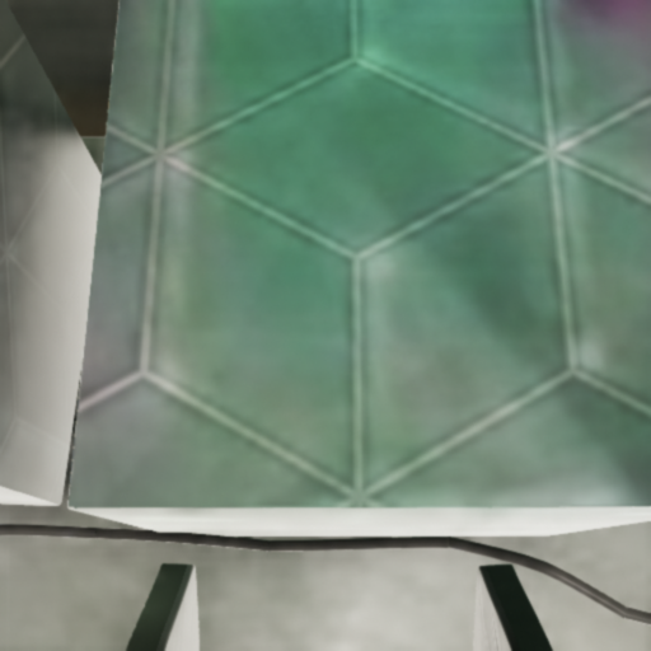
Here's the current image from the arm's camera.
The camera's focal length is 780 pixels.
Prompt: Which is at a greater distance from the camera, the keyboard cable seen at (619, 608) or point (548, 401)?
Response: That's the keyboard cable seen at (619, 608).

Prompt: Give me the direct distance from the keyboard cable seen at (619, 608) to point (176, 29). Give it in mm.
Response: Approximately 163 millimetres.

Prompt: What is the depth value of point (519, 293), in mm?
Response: It's 140 millimetres away.

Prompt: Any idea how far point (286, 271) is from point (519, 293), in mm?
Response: Estimated: 42 millimetres.

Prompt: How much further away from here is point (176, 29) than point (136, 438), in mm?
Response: Point (176, 29) is farther by 26 millimetres.

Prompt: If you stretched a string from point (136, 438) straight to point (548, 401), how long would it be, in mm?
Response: About 71 millimetres, straight-line.

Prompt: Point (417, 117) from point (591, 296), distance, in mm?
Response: It's about 48 millimetres.

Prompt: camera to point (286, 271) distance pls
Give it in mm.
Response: It's about 142 millimetres away.

